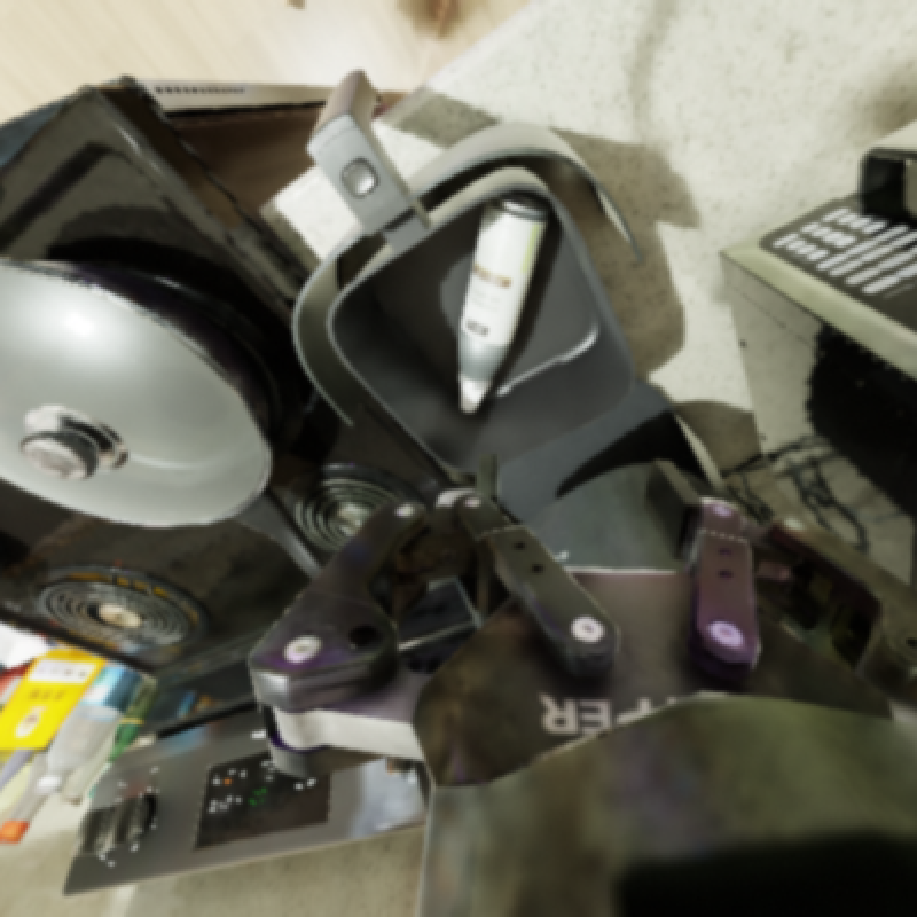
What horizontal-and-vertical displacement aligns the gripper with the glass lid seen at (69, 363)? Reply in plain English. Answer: To face the glass lid seen at (69, 363) head-on, the hand should translate 340 mm to the left and 16 mm up.
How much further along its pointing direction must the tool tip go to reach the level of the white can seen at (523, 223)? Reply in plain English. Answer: The approach-axis offset between the TCP and the white can seen at (523, 223) is 234 mm.
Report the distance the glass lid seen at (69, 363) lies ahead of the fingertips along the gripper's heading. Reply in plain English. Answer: The forward offset of the glass lid seen at (69, 363) from the gripper's fingertips along the gripper's axis is 162 mm.
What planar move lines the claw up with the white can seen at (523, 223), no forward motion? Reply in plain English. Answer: In the plane normal to the approach direction, the tool must move to align with the white can seen at (523, 223) by 12 mm to the left and 111 mm up.
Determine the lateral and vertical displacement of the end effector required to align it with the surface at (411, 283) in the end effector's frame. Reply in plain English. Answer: The sideways and vertical offset from the gripper's axis to the surface at (411, 283) is 120 mm to the left and 66 mm up.
